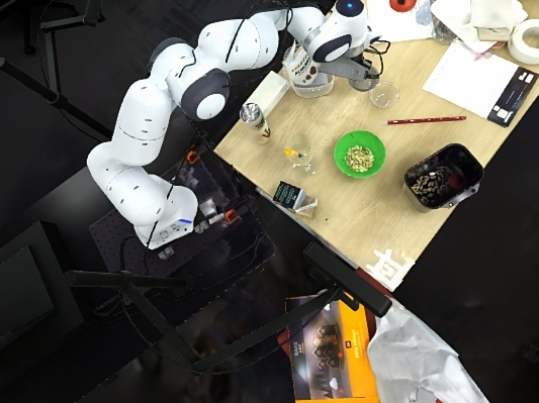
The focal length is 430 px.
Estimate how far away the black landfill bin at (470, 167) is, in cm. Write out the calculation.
Actual size ≈ 21.5 cm
Opposite edges: (409, 200), (476, 159)
Size in pixels = √((476 − 409)² + (200 − 159)²) = 79 px
Distance = focal length × actual size / size in pixels = 430 × 21.5 / 79 = 117.0 cm
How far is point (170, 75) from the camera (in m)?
0.89
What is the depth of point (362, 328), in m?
1.34
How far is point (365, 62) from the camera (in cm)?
126.7
